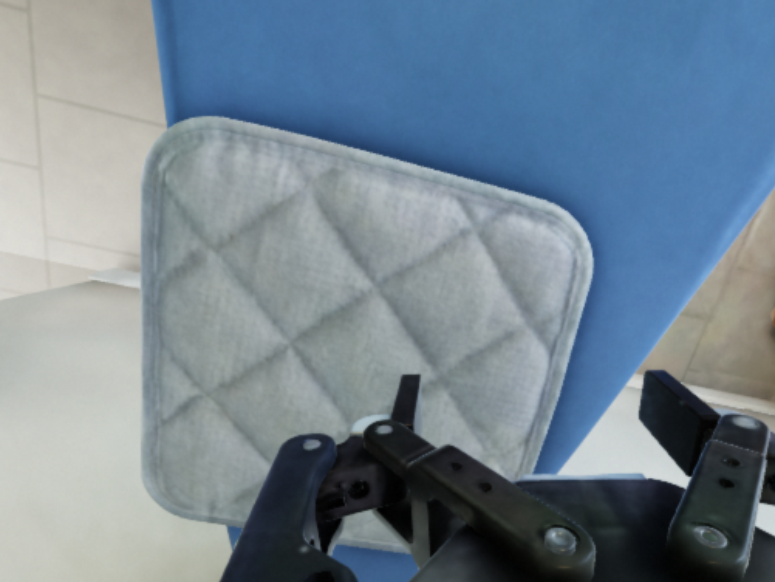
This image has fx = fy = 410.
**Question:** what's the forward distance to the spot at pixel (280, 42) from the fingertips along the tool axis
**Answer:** 0.052 meters

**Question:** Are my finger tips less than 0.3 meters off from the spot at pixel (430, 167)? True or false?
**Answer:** true

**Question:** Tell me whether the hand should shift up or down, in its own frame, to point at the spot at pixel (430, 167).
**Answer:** up

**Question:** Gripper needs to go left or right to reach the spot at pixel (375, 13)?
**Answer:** left

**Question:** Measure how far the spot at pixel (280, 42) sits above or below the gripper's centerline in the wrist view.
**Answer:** 0.133 meters up

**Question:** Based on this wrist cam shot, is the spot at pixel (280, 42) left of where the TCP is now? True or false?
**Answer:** true

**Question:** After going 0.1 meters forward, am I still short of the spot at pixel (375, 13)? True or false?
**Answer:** false

